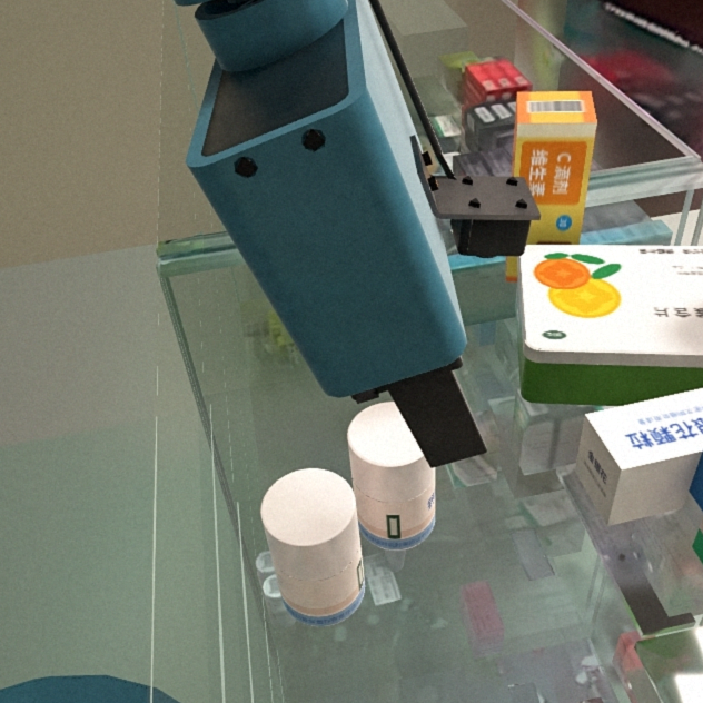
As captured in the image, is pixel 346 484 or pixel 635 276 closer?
pixel 346 484

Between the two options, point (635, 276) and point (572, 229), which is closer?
point (635, 276)

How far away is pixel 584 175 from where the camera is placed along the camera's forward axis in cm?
47.1

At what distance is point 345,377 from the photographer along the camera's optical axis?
0.217 m

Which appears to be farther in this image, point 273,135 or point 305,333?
point 305,333

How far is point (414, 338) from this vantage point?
0.208m

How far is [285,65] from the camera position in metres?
0.200

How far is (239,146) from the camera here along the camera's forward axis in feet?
0.564

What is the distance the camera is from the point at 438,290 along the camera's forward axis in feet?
0.661

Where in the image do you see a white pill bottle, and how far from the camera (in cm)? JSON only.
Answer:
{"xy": [408, 521], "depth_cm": 35.5}

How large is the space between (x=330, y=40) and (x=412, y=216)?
5.5 centimetres

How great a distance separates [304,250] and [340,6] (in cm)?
7.6

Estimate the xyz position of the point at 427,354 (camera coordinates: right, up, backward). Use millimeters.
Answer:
(22, -1, -212)

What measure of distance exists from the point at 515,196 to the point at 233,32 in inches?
4.35

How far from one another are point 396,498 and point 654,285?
22.0 cm

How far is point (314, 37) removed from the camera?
0.205m

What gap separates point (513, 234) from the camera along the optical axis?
257mm

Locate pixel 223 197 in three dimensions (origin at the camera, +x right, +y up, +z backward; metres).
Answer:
(-0.031, 0.037, -0.177)
